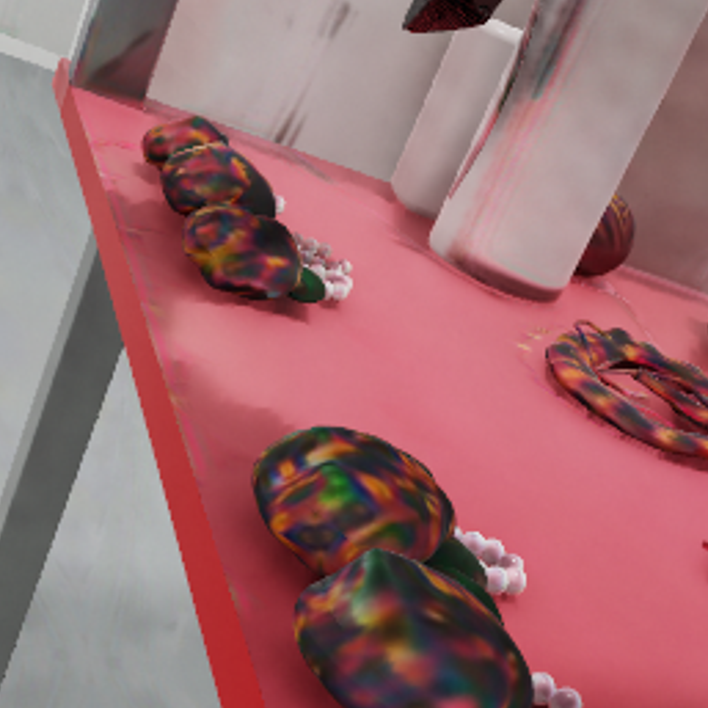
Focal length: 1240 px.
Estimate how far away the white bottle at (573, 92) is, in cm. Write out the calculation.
Physical span ≈ 8.0 cm
Opposite edges: (509, 59), (644, 129)
Apparent span = √((644 − 509)² + (129 − 59)²) = 152 px
Depth = focal length × physical span ÷ apparent span = 1240 × 8.0 ÷ 152 = 65.3 cm
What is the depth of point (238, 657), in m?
0.295
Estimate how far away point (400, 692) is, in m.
0.265
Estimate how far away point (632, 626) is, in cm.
38.4
